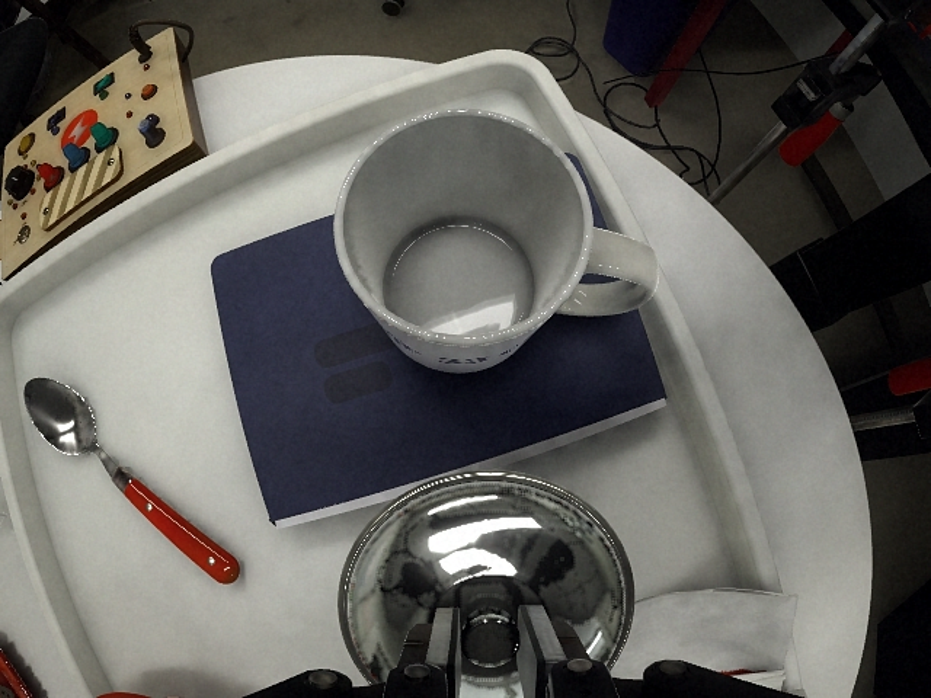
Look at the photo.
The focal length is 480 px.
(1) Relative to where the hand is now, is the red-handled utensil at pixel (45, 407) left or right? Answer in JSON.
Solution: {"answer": "left"}
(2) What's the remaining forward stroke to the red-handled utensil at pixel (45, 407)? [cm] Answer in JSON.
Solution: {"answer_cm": 10.4}
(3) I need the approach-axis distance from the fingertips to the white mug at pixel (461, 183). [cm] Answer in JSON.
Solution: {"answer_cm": 5.5}
